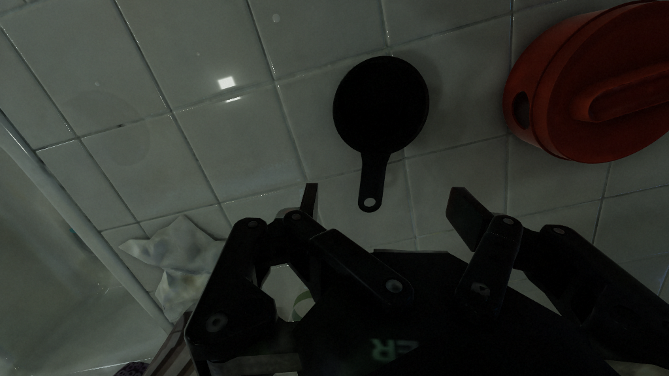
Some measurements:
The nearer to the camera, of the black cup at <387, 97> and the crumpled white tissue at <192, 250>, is the black cup.
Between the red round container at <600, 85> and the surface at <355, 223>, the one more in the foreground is the red round container at <600, 85>.
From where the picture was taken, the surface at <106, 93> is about 25.9cm away.
